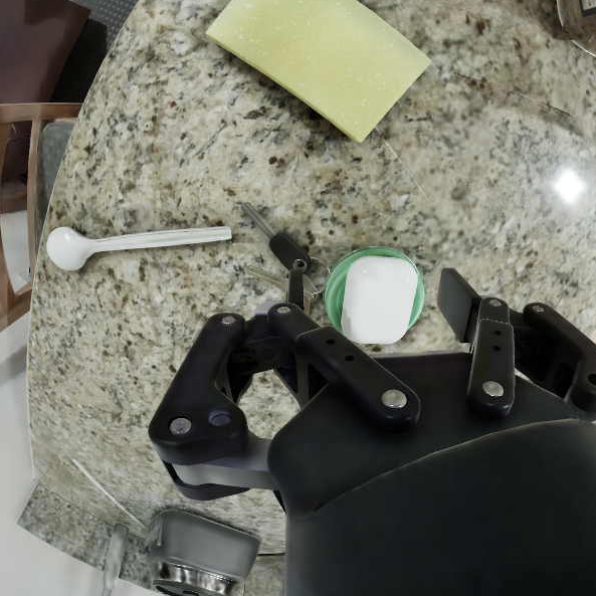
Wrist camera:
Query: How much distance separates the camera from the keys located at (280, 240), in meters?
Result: It's 0.218 metres away.
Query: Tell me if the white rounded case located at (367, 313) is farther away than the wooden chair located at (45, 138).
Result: No
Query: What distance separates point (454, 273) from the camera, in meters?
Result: About 0.147 metres from the camera.
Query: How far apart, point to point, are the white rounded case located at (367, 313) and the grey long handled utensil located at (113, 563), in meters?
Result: My estimate is 0.625 metres.
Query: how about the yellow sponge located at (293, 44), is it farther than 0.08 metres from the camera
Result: Yes
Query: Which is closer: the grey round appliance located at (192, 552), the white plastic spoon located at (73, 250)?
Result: The white plastic spoon is closer.
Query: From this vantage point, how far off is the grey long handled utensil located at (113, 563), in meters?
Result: I'd estimate 0.409 metres.
